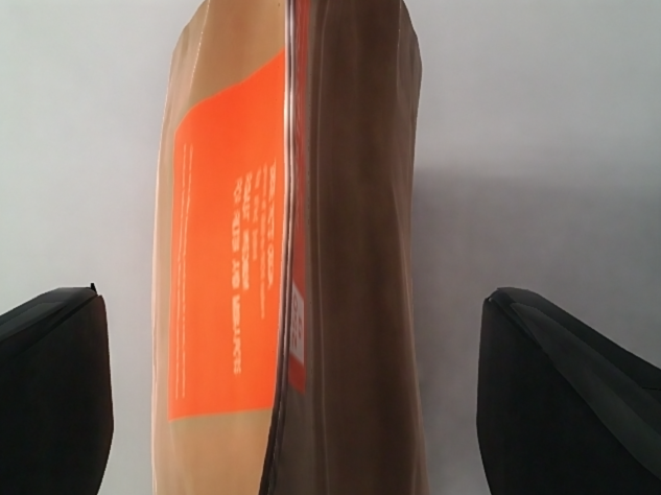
(1) distance from camera to point (71, 254)? Use mm.
Solution: It's 263 millimetres away.
(2) what is distance between point (521, 184) and point (21, 427)
Use mm.
Solution: It's about 222 millimetres.
(3) What is the range offset of point (521, 184) behind point (21, 427)? Use mm.
Solution: 196 millimetres.
(4) Does the camera see point (343, 391) at a greater distance than point (206, 213)?
Solution: No
(5) How far is point (608, 325) from me, looking through this camera? Use mm.
Solution: Maybe 256 millimetres.
(6) How far away from the viewer does point (18, 122) sit? Use mm.
Solution: Somewhere near 277 millimetres.
(7) Could you tell me how far apart point (206, 213) and point (608, 325) really are? Use mm.
Solution: Straight line: 164 millimetres.
(8) What is the true 3D distance from point (343, 391) to point (18, 122)? Use mm.
Solution: 203 millimetres
